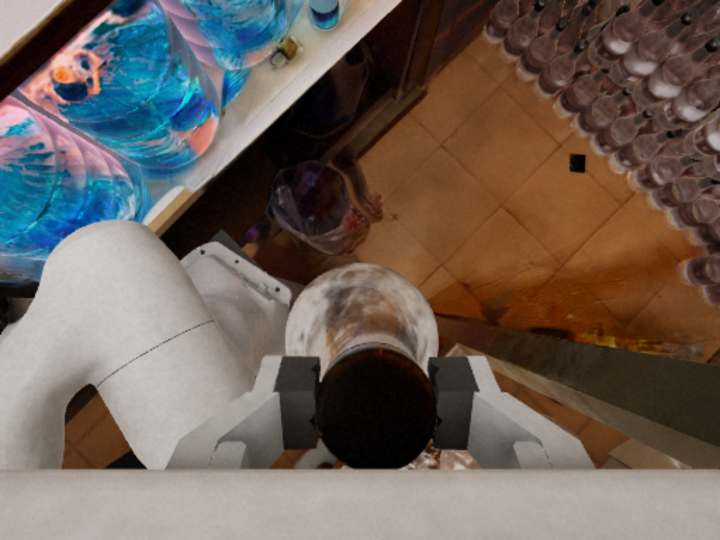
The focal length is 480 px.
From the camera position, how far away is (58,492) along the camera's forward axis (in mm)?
74

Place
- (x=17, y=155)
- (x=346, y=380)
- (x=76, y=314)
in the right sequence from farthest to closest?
1. (x=17, y=155)
2. (x=76, y=314)
3. (x=346, y=380)

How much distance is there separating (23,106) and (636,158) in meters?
1.70

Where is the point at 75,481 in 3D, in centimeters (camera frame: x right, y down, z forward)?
(-4.6, 3.4, 7.7)

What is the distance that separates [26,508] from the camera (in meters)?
0.07

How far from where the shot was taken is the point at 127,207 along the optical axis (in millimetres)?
964

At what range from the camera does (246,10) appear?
0.86 m

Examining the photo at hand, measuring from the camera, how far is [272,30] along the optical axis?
966 millimetres

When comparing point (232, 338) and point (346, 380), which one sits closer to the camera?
point (346, 380)

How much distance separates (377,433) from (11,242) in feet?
2.77

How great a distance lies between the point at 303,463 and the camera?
3.675ft

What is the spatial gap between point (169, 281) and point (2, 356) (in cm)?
12.5

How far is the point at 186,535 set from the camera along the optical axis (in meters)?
0.07

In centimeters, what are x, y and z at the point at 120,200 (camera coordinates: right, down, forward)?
(-46.9, -13.6, 93.9)

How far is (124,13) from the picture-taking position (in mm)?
662

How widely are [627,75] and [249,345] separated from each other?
1430mm

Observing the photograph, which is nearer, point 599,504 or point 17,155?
point 599,504
